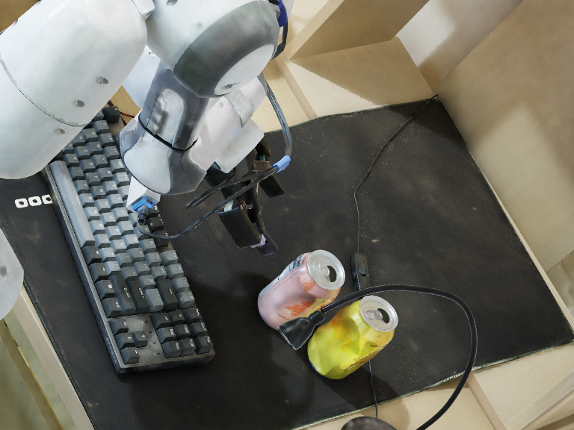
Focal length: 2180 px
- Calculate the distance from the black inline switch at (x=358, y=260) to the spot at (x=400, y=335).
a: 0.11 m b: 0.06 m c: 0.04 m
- a
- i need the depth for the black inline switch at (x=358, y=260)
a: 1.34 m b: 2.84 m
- b
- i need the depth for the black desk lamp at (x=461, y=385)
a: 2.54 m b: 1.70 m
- a
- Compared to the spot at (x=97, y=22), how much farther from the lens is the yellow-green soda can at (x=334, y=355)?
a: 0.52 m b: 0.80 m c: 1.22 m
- b
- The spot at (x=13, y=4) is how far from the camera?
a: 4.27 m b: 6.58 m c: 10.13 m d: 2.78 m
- d
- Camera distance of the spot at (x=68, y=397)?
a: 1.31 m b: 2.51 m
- b
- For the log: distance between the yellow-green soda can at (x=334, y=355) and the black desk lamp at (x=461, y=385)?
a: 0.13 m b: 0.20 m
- b
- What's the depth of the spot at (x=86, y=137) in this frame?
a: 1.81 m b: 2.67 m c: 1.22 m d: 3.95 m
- b
